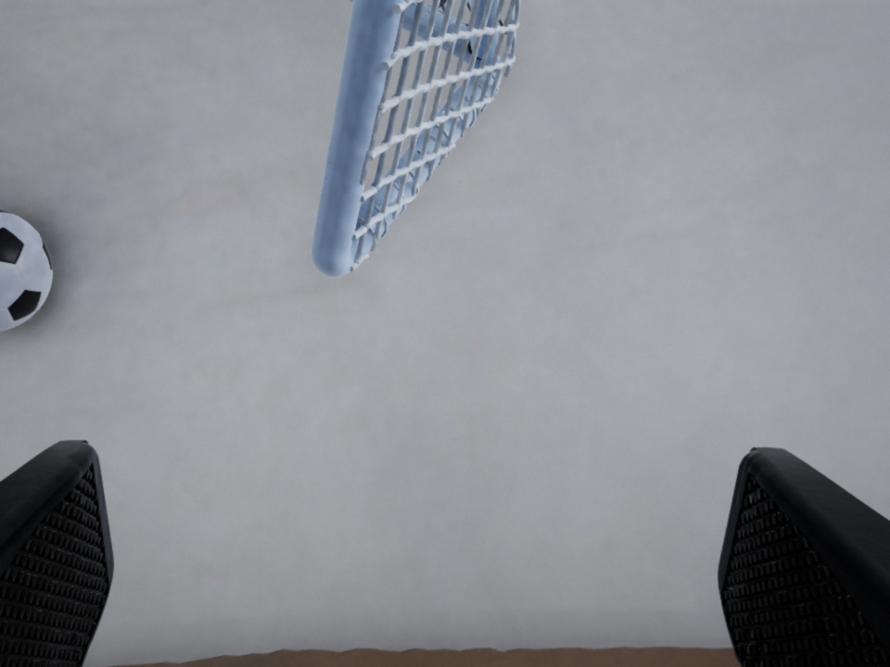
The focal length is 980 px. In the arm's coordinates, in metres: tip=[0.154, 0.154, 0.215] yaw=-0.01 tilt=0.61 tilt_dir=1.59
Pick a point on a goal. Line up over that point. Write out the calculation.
Goal: at (342, 224)
Spot straight below the gripper: (428, 513)
Gap right in the image ~ -0.017 m
Gap up in the image ~ 0.054 m
Image right, in the arm's axes = (cos(yaw), sin(yaw)) = (cos(-0.01), sin(-0.01)) = (1.000, -0.010)
Image up, in the arm's axes = (-sin(yaw), cos(yaw)) = (0.010, 1.000)
Move = gap right * image right + gap up * image up = -0.017 * (1.000, -0.010) + 0.054 * (0.010, 1.000) = (-0.016, 0.054) m
Goal = tip + move = (0.154, 0.154) + (-0.016, 0.054) = (0.138, 0.208) m
Distance to move = sqrt((-0.016)**2 + 0.054**2) = 0.056 m
Lined up before the move (within 0.02 m)? 0.056 >= 0.02, so no
